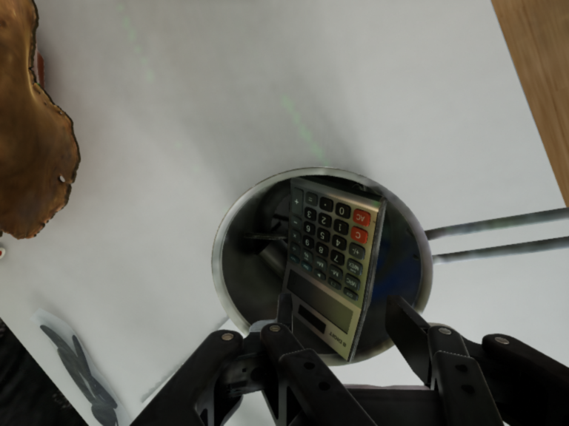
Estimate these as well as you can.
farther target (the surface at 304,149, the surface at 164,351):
The surface at 164,351
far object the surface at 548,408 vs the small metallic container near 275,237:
The small metallic container near 275,237
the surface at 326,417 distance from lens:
6.5 centimeters
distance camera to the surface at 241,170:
31.8 centimeters
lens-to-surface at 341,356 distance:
24.3 centimeters
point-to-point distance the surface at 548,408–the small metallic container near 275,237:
22.5 centimeters
